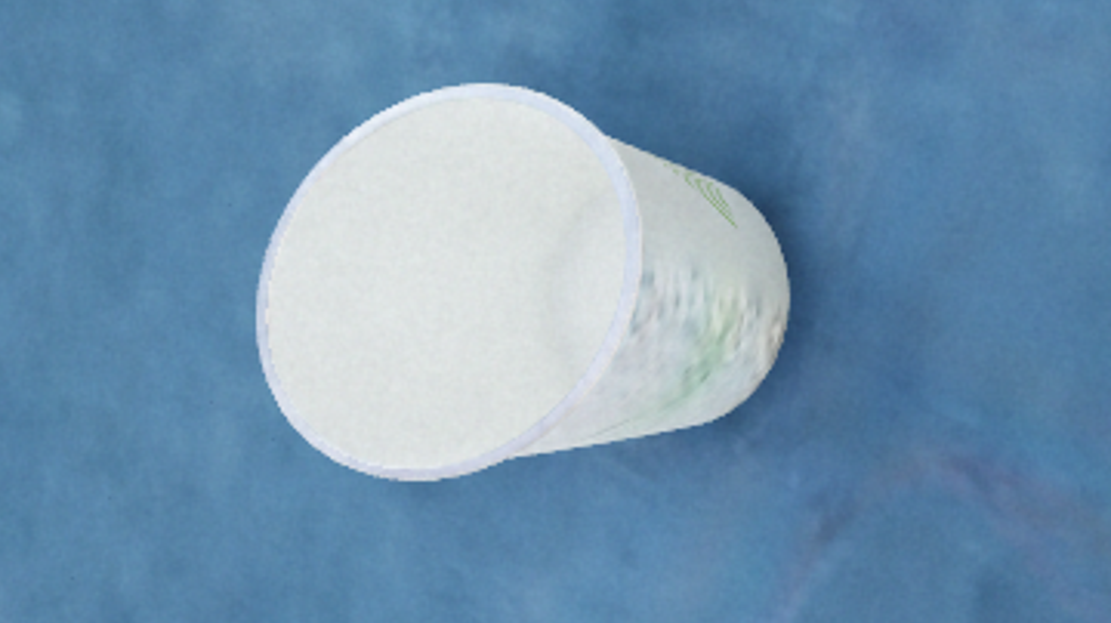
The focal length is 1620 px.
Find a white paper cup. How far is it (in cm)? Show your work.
Position in the image: (495, 306)
Opposite edges: (256, 323), (761, 216)
Size in the image = √((761 − 256)² + (323 − 216)²) = 516 px
Physical size ≈ 9.7 cm
Depth = focal length × physical size ÷ size in the image = 1620 × 9.7 ÷ 516 = 30.5 cm
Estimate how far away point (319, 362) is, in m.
0.298
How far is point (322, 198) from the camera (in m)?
0.286
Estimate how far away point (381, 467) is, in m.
0.279
